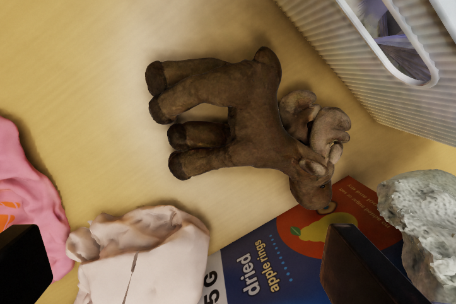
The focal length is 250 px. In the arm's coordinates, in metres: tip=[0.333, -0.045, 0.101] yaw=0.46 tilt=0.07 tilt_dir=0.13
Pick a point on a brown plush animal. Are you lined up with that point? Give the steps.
Brown plush animal: pixel (241, 82)
Where the gripper would land: (193, 127)
Error right in the picture ≈ 0.042 m
Error up in the picture ≈ 0.045 m
Picture right, in the arm's axes = (cos(yaw), sin(yaw)) = (cos(0.46), sin(0.46)) = (0.896, 0.444)
Picture up, in the arm's axes = (-sin(yaw), cos(yaw)) = (-0.444, 0.896)
Move = error right × picture right + error up × picture up = 0.042 × (0.896, 0.444) + 0.045 × (-0.444, 0.896) = (0.018, 0.059) m
New position = tip + move = (0.333, -0.045) + (0.018, 0.059) = (0.351, 0.014) m
Length of the move = √(0.018² + 0.059²) = 0.062 m
Lined up (within 0.02 m)? 0.062 ≥ 0.02, so no
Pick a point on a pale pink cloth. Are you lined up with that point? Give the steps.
Pale pink cloth: pixel (168, 260)
Where the gripper would land: (193, 127)
Error right in the picture ≈ -0.033 m
Error up in the picture ≈ -0.138 m
Picture right, in the arm's axes = (cos(yaw), sin(yaw)) = (cos(0.46), sin(0.46)) = (0.896, 0.444)
Picture up, in the arm's axes = (-sin(yaw), cos(yaw)) = (-0.444, 0.896)
Move = error right × picture right + error up × picture up = -0.033 × (0.896, 0.444) + (-0.138) × (-0.444, 0.896) = (0.032, -0.138) m
New position = tip + move = (0.333, -0.045) + (0.032, -0.138) = (0.365, -0.183) m
Length of the move = √(0.032² + (-0.138)²) = 0.142 m
Lined up (within 0.02 m)? 0.142 ≥ 0.02, so no
